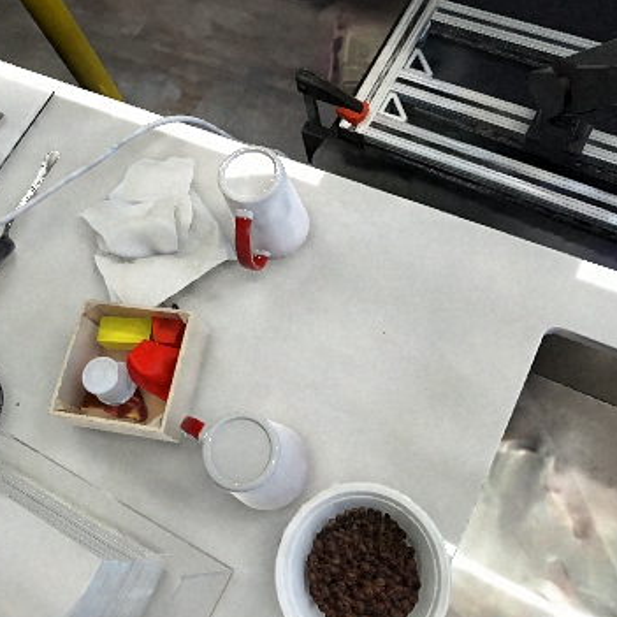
[INFO] length of the red white mug near 268,238: 5.3 in
[INFO] the white napkin near 167,238 ↔ the red white mug near 268,238 distance: 5.0 in
[INFO] the red white mug near 268,238 z distance from camera: 28.2 in
